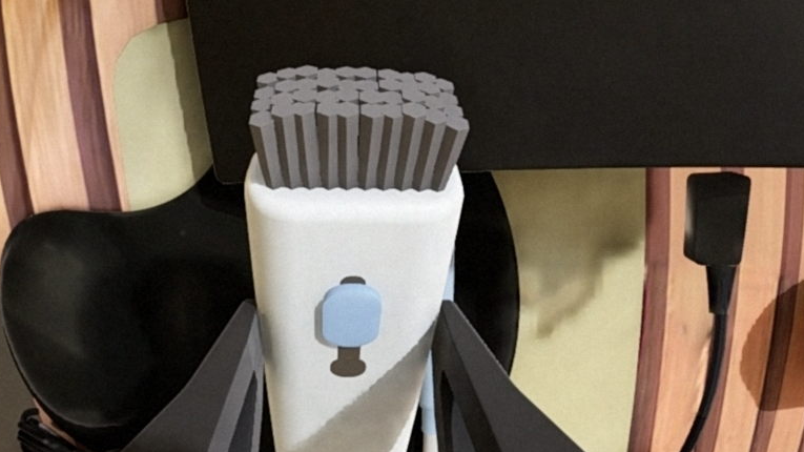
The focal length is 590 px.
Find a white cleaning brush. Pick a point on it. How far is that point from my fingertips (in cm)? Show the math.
Where the fingertips would meet: at (347, 317), depth ≈ 12.8 cm
White cleaning brush: at (352, 313), depth ≈ 10.7 cm
Ahead = object depth - fingertip depth = 10.7 - 12.8 = -2.1 cm
Right of the fingertips ≈ 0.0 cm
Down from the fingertips ≈ -0.3 cm
Total distance = √(ahead² + right² + down²) = √((-2.1)² + 0.0² + (-0.3)²) = 2.1 cm
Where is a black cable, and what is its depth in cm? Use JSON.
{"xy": [724, 240], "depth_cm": 12.3}
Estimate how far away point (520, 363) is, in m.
0.23
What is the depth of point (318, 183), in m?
0.10
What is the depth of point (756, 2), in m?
0.10
